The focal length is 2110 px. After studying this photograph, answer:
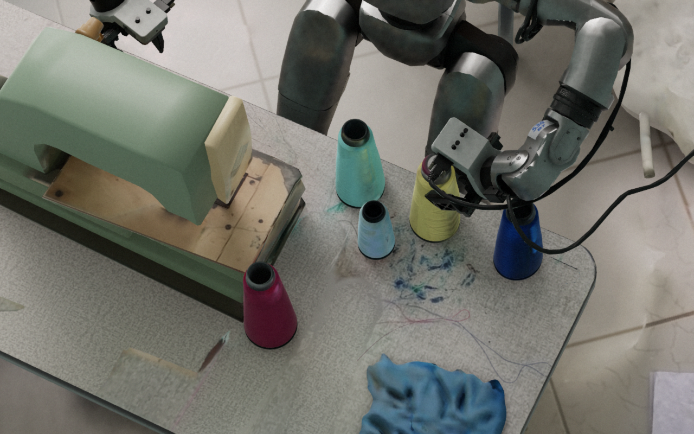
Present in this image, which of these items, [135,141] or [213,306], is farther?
[213,306]

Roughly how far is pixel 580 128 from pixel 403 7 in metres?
0.349

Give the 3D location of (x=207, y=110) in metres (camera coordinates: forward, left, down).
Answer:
(2.599, 0.172, -0.131)

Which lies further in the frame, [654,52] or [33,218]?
[654,52]

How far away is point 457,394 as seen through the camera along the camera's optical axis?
2.743 m

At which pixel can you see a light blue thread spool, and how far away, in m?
(375, 211), 2.794 m

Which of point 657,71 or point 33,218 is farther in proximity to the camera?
point 657,71

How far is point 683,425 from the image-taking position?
344.5 centimetres

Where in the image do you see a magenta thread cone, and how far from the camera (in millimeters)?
(261, 325), 2739 millimeters

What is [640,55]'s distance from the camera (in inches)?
142.18

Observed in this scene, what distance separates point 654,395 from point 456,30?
820 mm

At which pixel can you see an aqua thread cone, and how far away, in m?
(353, 138), 2.799 m

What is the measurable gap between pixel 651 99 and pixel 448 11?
74.1cm

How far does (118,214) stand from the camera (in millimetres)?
2793

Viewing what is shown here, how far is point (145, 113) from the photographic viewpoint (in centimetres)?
260.6

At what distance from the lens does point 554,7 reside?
2.572m

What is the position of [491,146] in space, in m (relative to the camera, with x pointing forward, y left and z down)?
(2.633, -0.181, -0.088)

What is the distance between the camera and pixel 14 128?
8.965 feet

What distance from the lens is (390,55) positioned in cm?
300.9

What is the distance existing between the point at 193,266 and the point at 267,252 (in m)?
0.101
